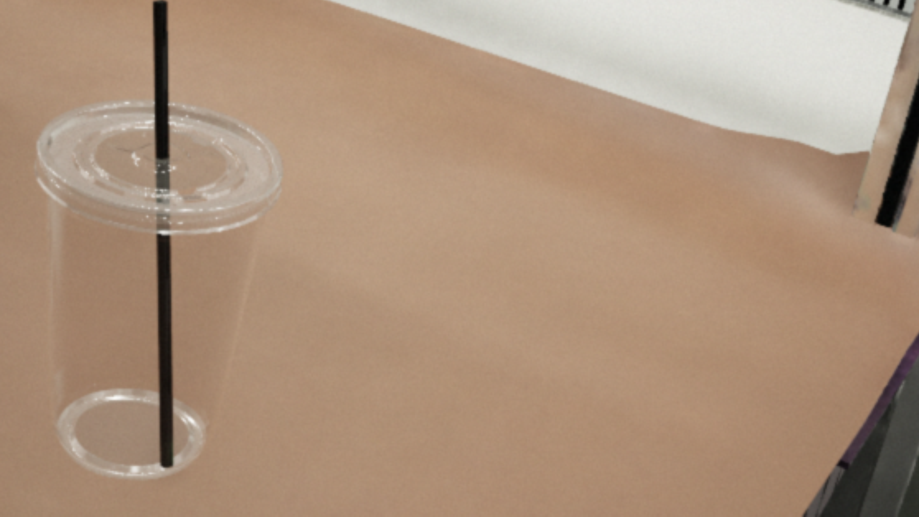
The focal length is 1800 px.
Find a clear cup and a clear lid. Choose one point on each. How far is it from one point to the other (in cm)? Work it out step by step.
Clear cup: at (142, 340), depth ~ 73.0 cm
Clear lid: at (144, 195), depth ~ 70.8 cm
Difference across the image ~ 5.9 cm
Depth difference = 73.0 - 70.8 = 2.2 cm
Straight-line distance = sqrt(difference across the image**2 + depth difference**2) = sqrt(5.9**2 + 2.2**2) = 6.3 cm
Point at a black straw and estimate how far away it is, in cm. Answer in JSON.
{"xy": [162, 30], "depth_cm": 72.6}
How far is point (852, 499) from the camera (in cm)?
134.3
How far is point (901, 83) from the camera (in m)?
1.037
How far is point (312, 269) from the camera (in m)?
0.965
